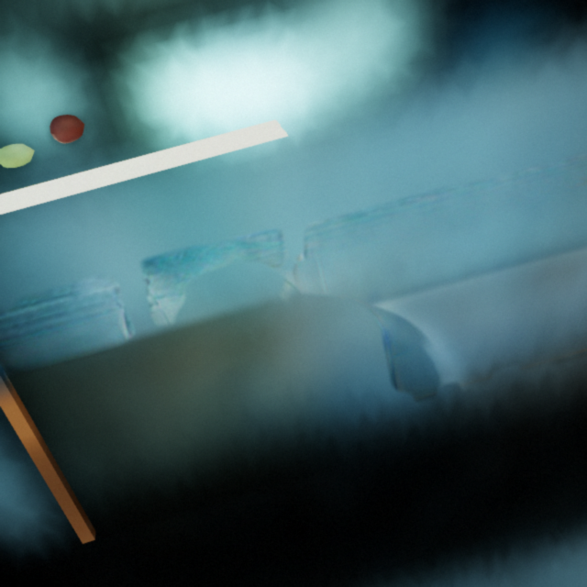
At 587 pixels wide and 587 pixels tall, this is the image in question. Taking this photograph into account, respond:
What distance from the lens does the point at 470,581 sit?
1171 mm

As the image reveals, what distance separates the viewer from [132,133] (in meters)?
0.673

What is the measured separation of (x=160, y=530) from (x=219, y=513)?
0.274 feet

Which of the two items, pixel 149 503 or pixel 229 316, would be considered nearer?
pixel 229 316

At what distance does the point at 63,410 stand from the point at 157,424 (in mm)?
112

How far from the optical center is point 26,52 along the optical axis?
2.028ft

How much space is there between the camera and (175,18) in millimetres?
627

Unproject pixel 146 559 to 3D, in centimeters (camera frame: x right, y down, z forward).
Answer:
(-20.8, 37.7, 99.0)

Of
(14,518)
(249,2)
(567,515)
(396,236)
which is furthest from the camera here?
(567,515)

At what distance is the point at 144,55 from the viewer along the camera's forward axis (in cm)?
63.8

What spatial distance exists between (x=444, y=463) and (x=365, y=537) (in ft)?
0.569

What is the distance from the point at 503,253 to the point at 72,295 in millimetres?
494

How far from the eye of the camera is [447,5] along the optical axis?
667mm

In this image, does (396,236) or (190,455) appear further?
(190,455)

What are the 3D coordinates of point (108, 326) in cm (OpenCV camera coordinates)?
(-20.6, 3.7, 78.0)

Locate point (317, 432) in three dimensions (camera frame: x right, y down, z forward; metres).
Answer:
(0.032, 0.183, 0.925)

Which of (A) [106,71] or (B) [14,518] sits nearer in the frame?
(A) [106,71]

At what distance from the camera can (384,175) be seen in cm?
74.8

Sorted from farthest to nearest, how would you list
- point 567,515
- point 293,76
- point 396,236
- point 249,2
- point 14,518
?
point 567,515
point 14,518
point 396,236
point 293,76
point 249,2

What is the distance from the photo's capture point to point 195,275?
767mm

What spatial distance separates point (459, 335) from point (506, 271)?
100 mm

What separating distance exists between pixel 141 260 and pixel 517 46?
0.443 m

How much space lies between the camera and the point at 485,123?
739 mm
